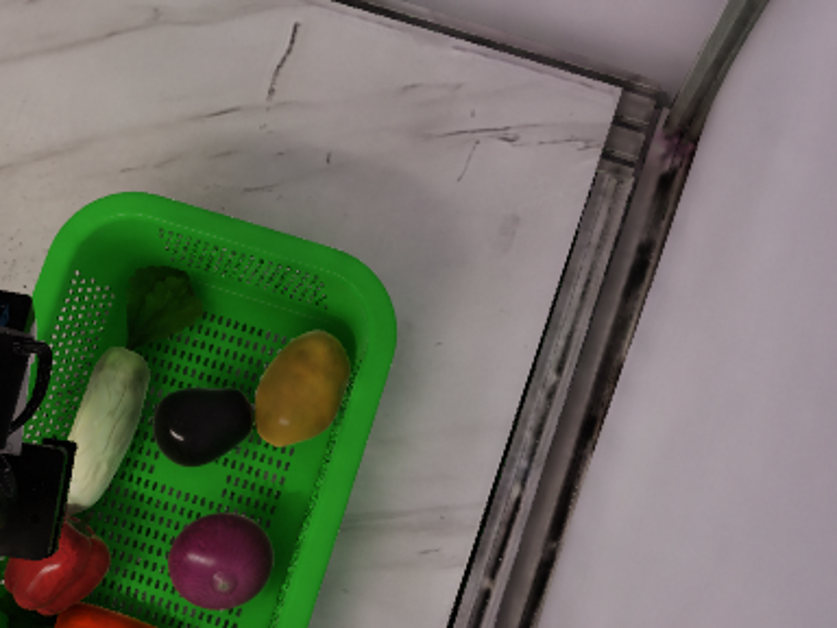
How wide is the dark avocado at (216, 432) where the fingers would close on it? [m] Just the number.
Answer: 0.074
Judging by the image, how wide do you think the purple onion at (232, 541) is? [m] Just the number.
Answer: 0.076
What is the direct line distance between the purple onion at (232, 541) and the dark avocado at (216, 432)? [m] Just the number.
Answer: 0.081
